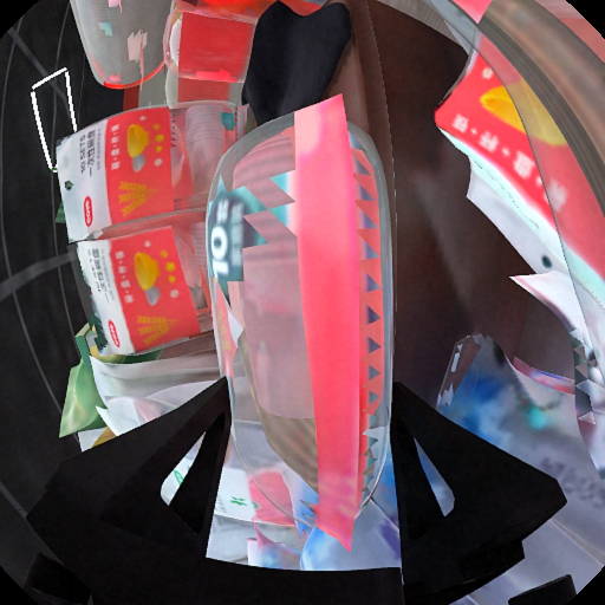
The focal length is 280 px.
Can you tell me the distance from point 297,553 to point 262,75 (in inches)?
14.49

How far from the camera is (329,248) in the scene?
0.056m

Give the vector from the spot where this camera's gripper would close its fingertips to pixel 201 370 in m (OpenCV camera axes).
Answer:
(-0.121, 0.042, 0.191)

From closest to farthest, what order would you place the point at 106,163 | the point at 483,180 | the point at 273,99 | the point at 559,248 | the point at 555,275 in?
the point at 559,248
the point at 555,275
the point at 483,180
the point at 273,99
the point at 106,163

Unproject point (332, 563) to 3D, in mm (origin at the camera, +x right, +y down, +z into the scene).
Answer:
(17, 144, 104)

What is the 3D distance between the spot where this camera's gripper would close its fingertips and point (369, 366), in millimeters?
38

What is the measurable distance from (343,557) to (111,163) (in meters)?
0.391

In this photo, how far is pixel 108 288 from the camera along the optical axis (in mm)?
255

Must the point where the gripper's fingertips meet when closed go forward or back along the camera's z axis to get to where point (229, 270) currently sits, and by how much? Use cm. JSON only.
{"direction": "back", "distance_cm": 3.8}

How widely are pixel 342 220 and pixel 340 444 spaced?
2.35 inches

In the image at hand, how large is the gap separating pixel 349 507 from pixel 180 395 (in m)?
0.227

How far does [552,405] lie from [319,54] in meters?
0.253

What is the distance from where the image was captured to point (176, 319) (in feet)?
0.983

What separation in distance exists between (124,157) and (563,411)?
1.401 feet

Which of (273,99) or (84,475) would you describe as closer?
(84,475)

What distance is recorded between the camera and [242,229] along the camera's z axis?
2.56 inches

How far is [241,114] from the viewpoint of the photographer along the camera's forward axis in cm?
29.9

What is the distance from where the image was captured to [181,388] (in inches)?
10.26

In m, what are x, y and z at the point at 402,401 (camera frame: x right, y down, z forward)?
(0.036, 0.035, 0.090)

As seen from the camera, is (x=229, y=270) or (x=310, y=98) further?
(x=310, y=98)

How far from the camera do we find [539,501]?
29 millimetres

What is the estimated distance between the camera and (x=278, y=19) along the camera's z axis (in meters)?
0.113

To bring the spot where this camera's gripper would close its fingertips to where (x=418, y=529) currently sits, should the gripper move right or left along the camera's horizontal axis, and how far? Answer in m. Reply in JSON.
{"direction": "right", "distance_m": 0.036}

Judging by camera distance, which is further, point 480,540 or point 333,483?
point 333,483

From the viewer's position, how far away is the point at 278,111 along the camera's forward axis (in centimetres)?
20.0

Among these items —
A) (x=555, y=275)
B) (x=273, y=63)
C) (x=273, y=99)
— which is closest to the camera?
(x=555, y=275)

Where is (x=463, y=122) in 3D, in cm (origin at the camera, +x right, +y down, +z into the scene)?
(6.8, -7.7, 8.6)
